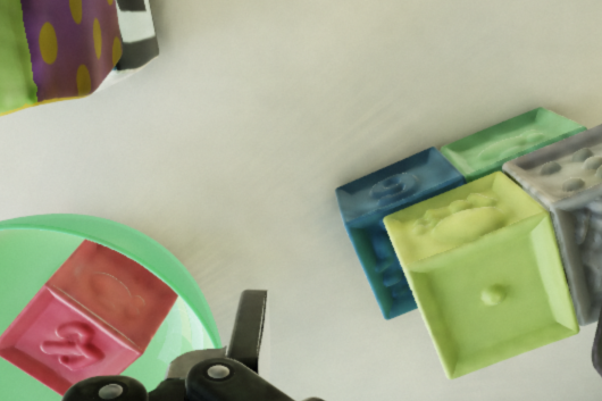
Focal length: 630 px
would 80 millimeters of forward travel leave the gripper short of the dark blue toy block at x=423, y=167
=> Yes
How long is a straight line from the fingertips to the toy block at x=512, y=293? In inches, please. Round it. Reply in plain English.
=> The toy block at x=512, y=293 lies roughly 3 inches from the fingertips.
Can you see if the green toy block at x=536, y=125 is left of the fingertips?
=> No
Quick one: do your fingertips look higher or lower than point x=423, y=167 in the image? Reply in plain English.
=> In the image, the fingertips appear lower than point x=423, y=167.
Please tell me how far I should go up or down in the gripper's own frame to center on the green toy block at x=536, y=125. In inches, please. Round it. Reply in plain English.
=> The TCP, moving up or down in the tool frame to center on the green toy block at x=536, y=125, needs to go 1 inch up.
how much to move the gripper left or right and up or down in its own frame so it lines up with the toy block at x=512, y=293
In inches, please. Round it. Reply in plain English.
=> The sideways and vertical offset from the gripper's axis to the toy block at x=512, y=293 is 2 inches right and 1 inch down.
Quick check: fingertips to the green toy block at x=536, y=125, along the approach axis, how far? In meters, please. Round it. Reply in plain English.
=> In the pointing direction, the distance still to close between the jaws and the green toy block at x=536, y=125 is 0.14 meters.
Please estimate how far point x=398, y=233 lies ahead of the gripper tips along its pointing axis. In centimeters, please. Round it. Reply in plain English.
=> Ignoring sideways offset, point x=398, y=233 is ahead of the fingertips along the tool axis by 8 centimeters.
